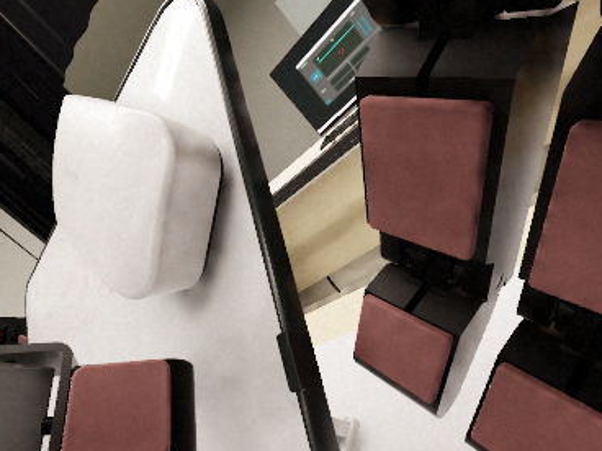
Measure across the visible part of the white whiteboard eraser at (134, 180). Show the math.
Physical size ≈ 5.4 cm
Edges: (115, 290), (147, 111)
Size in the image = sqrt((147 - 115)^2 + (290 - 111)^2) = 182 px
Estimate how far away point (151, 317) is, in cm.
15.1
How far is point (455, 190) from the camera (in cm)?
6.1
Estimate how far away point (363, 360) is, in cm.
9.6
